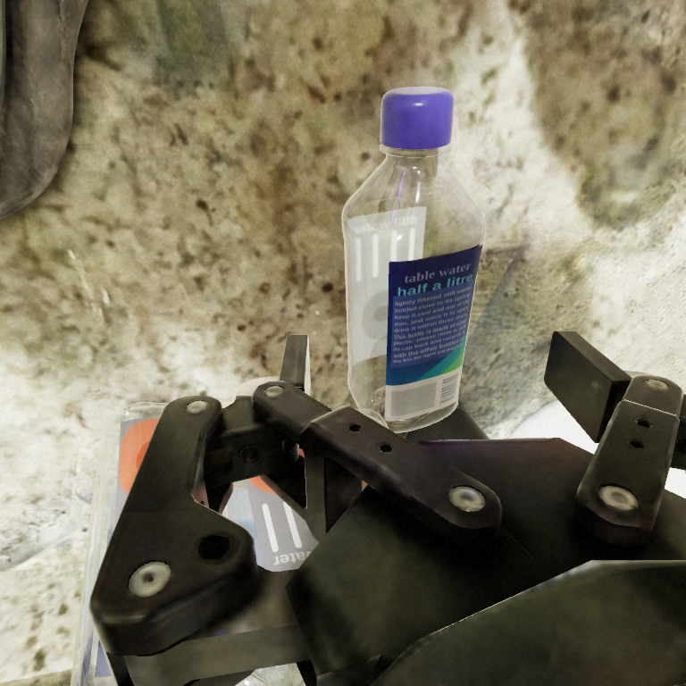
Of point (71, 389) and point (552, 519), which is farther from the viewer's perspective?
point (71, 389)

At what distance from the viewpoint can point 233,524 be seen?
75 mm

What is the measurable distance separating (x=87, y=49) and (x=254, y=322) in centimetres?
14.1

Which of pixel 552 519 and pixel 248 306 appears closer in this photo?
pixel 552 519

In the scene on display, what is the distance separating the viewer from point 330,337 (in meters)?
0.285

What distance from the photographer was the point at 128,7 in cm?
16.8

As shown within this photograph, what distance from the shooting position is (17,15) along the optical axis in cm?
15.1

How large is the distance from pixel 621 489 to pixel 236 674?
7.2cm

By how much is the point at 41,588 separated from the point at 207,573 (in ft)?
1.062

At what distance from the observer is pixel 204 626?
2.69 inches

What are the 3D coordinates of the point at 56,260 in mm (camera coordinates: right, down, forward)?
(-132, -38, 207)

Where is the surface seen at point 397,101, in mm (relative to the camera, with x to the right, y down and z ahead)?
(22, -97, 182)

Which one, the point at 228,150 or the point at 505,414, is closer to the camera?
the point at 228,150

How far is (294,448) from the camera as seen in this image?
0.119 meters

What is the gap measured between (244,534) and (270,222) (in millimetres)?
184

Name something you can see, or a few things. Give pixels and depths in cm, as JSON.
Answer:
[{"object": "water bottle", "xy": [429, 276], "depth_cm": 20.7}]

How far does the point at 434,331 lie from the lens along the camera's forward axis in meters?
0.228

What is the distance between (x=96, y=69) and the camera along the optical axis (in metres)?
0.175
